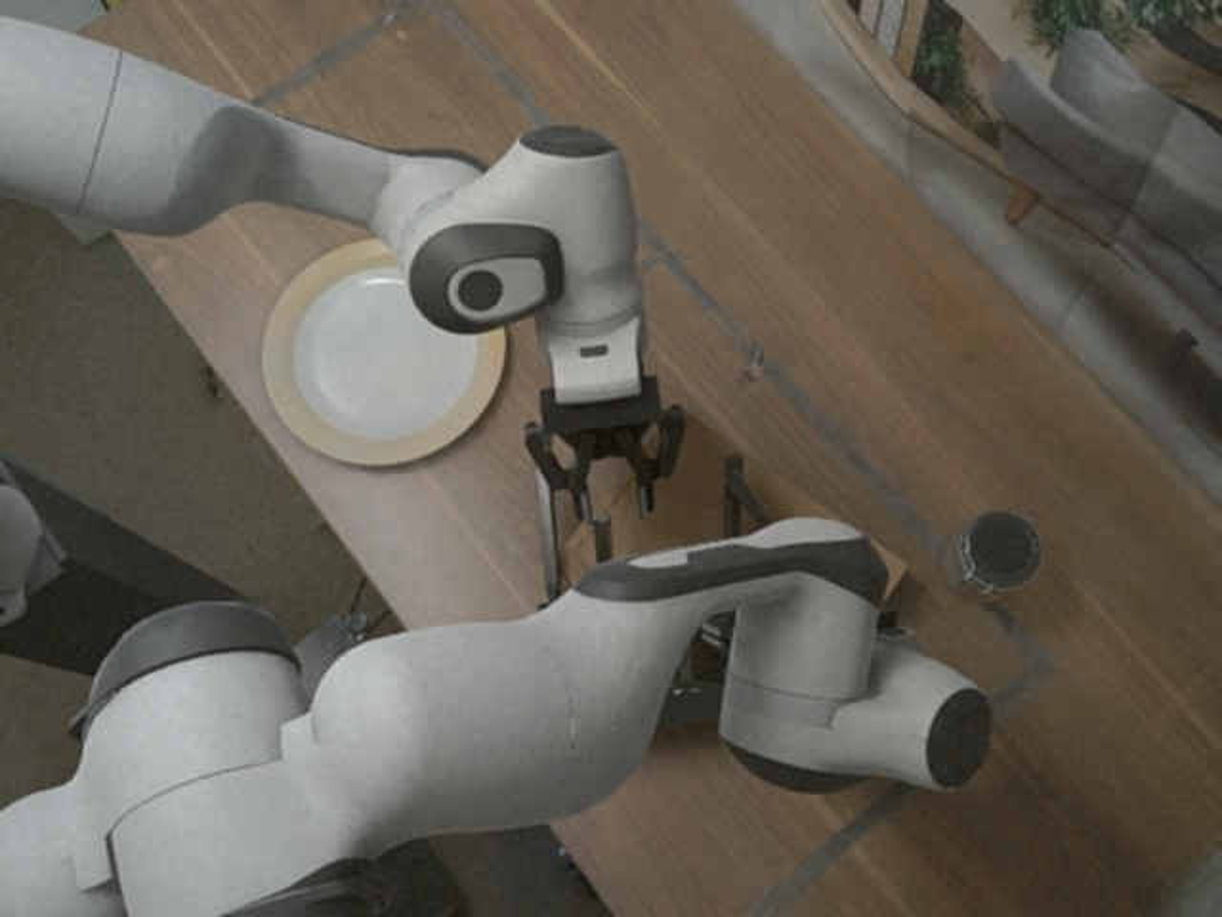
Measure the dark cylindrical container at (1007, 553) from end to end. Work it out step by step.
True span ≈ 10.2 cm
Edge pixels: (943, 566), (1040, 543)
Apparent span = √((1040 − 943)² + (566 − 543)²) = 100 px
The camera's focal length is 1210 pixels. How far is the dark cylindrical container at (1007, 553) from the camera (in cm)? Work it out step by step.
Depth = focal length × true span / apparent span = 1210 × 10.2 / 100 = 123.4 cm
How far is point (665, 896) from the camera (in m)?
1.157
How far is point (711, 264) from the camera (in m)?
1.344
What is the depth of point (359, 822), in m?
0.583
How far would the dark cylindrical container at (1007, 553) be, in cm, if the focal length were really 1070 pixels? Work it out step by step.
Depth = focal length × true span / apparent span = 1070 × 10.2 / 100 = 109.1 cm
